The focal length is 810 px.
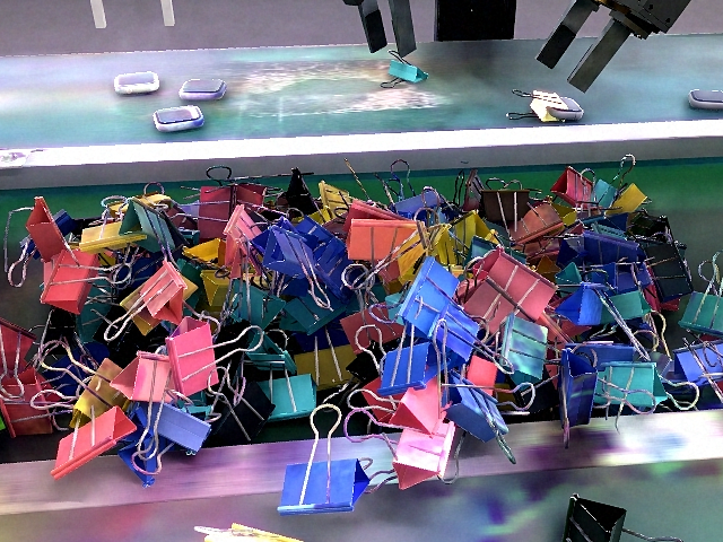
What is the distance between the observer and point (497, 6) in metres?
1.513

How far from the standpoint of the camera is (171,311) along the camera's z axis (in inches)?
20.21

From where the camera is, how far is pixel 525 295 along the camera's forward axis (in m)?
0.516

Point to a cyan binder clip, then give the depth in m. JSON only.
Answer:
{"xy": [414, 73], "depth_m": 0.974}

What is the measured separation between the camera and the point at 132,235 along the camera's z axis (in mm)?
537

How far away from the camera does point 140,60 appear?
1.061m

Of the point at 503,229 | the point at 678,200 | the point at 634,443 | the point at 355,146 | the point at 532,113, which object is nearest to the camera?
the point at 634,443

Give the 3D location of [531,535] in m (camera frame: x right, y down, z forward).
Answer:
(0.091, 0.142, 0.432)

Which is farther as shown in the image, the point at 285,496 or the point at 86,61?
the point at 86,61

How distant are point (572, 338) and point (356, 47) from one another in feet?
2.093

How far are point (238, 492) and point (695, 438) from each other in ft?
0.898

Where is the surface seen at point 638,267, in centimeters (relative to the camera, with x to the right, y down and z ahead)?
(20.7, -0.3, 59.9)

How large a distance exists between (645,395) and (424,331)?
14.6 centimetres

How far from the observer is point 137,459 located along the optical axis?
0.479 m

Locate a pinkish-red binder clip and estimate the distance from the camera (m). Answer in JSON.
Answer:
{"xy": [513, 280], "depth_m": 0.520}

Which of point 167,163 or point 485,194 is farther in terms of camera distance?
point 167,163

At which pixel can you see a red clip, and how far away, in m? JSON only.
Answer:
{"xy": [365, 213], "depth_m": 0.528}

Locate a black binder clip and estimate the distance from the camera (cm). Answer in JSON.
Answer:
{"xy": [296, 199], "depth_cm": 62.5}

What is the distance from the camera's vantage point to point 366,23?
3.104 ft

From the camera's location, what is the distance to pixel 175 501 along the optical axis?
45.8cm

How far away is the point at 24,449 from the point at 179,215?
0.200 metres
